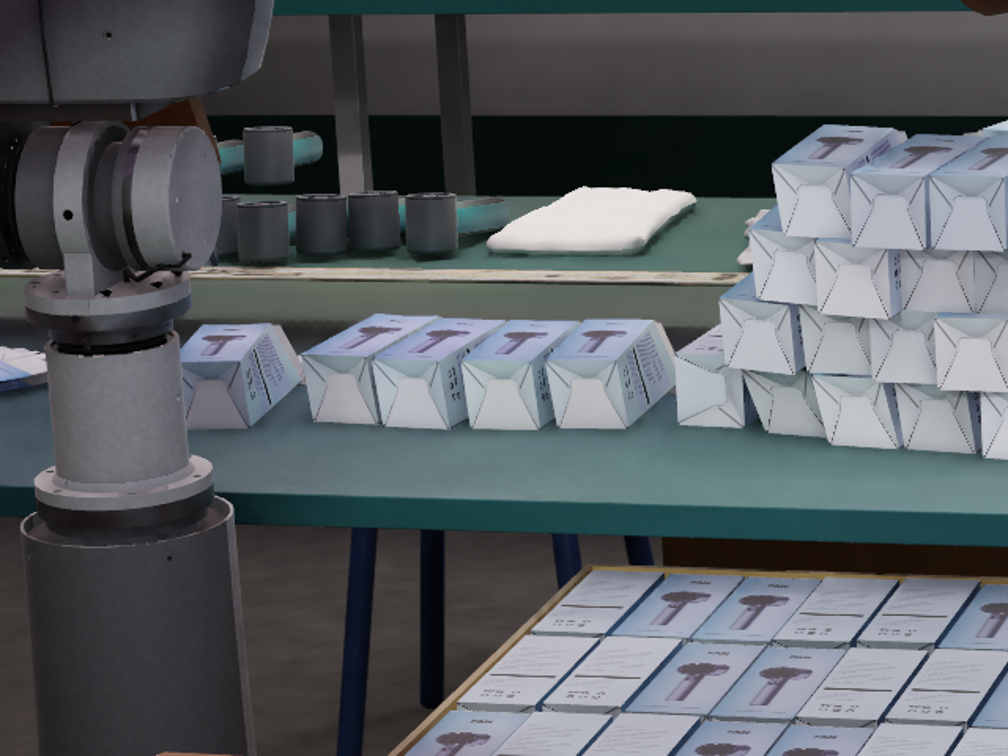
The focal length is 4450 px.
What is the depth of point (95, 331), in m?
3.29
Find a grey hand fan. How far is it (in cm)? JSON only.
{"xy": [271, 240], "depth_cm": 431.1}
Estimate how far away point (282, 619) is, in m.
5.75
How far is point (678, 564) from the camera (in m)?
4.68
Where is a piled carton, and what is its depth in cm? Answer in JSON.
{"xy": [876, 205], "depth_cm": 340.1}
